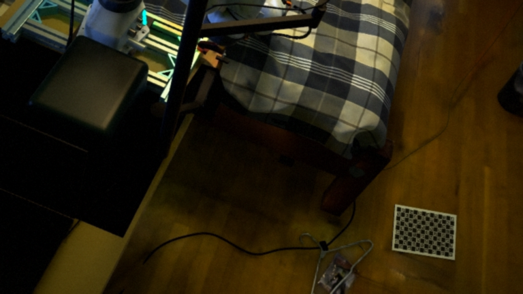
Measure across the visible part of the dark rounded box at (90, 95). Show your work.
True span ≈ 22.4 cm
Edges: (47, 74), (130, 115)
Span in the image = √((130 - 47)² + (115 - 74)²) = 93 px
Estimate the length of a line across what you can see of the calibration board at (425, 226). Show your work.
True span ≈ 19.9 cm
Edges: (420, 255), (428, 210)
Span in the image = √((428 - 420)² + (255 - 210)²) = 46 px
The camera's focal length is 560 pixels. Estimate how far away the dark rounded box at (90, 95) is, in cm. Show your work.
Distance = focal length · true span / span in the image = 560 · 22.4 / 93 = 134.9 cm
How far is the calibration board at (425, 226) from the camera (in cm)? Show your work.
Distance = focal length · true span / span in the image = 560 · 19.9 / 46 = 242.3 cm
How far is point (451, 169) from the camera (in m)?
2.712
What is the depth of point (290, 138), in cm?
206.2
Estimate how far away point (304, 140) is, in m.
2.048
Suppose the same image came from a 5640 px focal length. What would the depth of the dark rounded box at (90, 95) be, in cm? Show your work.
Distance = focal length · true span / span in the image = 5640 · 22.4 / 93 = 1358.5 cm
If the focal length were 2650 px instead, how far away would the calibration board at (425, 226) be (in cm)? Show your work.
Distance = focal length · true span / span in the image = 2650 · 19.9 / 46 = 1146.4 cm
